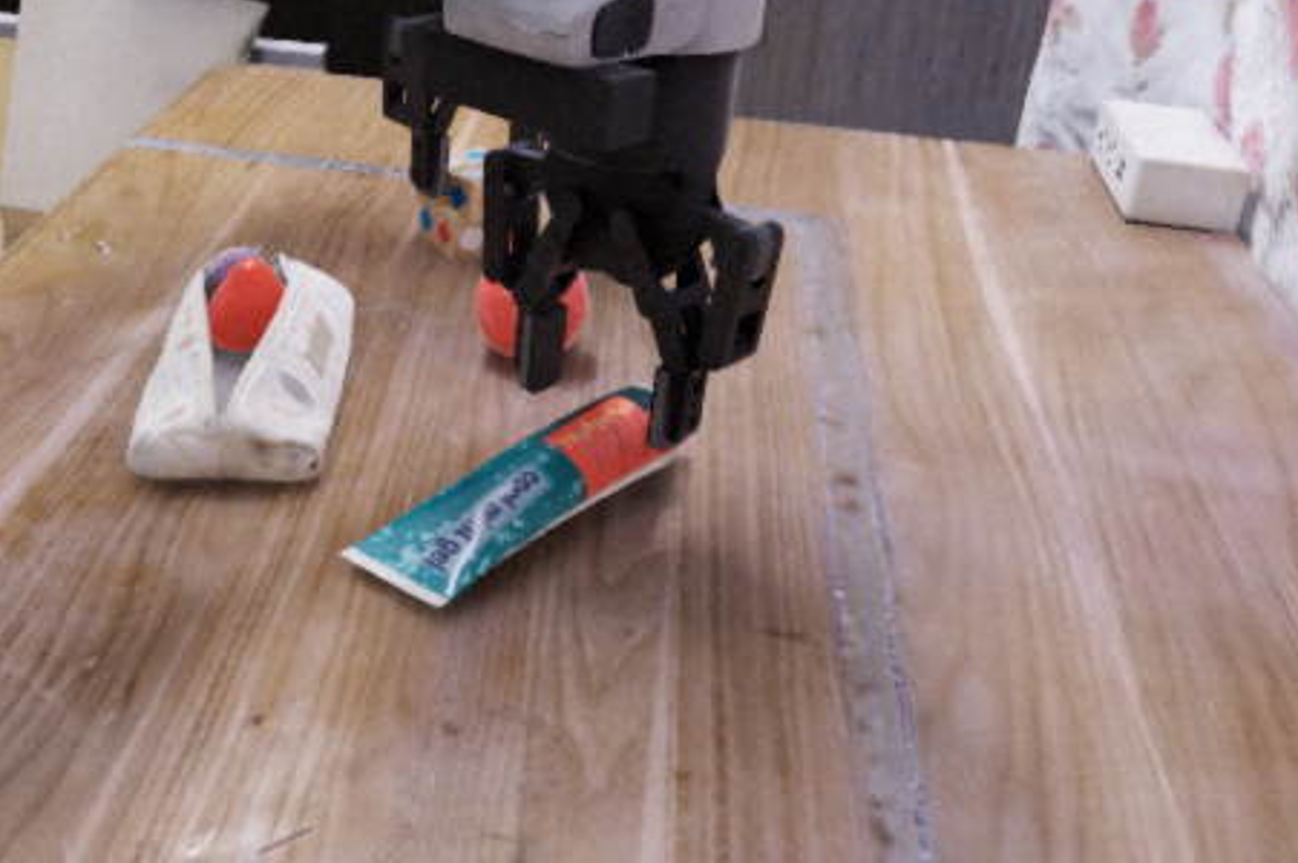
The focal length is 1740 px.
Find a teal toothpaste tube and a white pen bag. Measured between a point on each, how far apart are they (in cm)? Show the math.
Teal toothpaste tube: at (611, 430), depth: about 74.1 cm
White pen bag: at (228, 427), depth: about 74.4 cm
Difference across the image: about 16.3 cm
Depth difference = 74.4 - 74.1 = 0.3 cm
Total distance = sqrt(difference across the image^2 + depth difference^2) = sqrt(16.3^2 + 0.3^2) = 16.3 cm
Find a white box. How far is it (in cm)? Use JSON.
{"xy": [1169, 185], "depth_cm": 112.1}
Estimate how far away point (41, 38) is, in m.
2.436
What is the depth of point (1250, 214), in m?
1.145
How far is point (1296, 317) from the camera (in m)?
1.002
